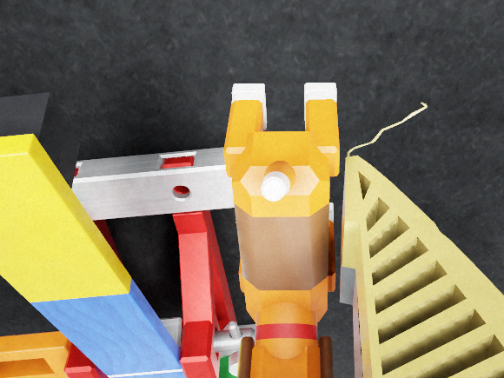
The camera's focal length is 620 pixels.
Are my finger tips less than 4 inches off from the orange-handled rod at (34, 365)? Write 1 for yes and 0 for no.
0
Are my finger tips less than 7 inches off from the plank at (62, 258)? Write 1 for yes and 0 for no.
1
